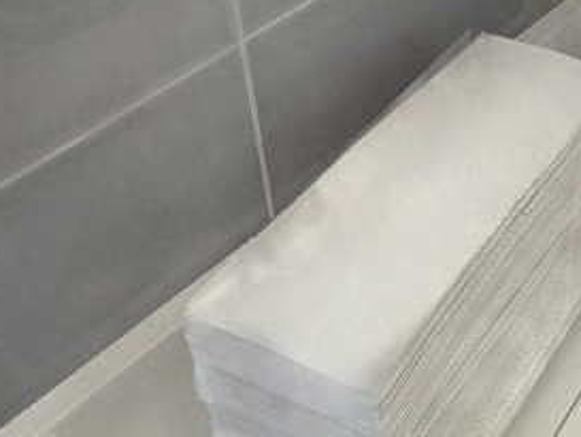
camera depth of the point at (211, 128) - 0.474 m
the point at (211, 128)–the point at (479, 180) distance - 0.119 m
range to the point at (369, 182) - 0.448 m
camera-to-point at (541, 227) distance - 0.478 m
the point at (479, 180) camera depth - 0.441 m
depth to the point at (235, 109) - 0.480 m
distance between the point at (79, 256) and the point at (235, 109) - 0.093 m
lens-to-point at (79, 256) distance - 0.448 m
